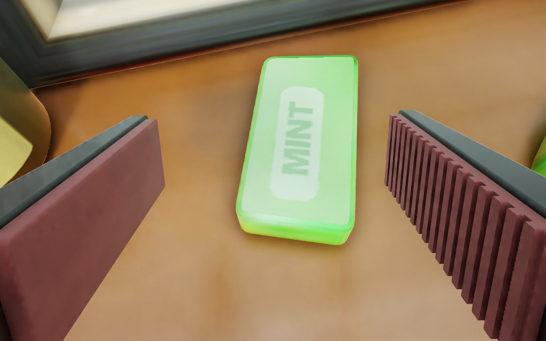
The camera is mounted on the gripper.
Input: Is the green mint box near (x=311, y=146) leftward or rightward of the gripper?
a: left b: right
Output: b
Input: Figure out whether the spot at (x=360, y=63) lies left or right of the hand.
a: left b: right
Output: b
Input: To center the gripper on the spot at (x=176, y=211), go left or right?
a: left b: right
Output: a
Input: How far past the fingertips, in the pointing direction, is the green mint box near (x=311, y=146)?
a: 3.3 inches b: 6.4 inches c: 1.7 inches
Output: c
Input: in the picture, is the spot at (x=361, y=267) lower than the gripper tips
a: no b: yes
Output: b
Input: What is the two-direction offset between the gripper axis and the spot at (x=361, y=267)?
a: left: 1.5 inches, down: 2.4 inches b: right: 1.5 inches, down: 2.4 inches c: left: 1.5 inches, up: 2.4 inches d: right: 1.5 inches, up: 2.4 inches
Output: b
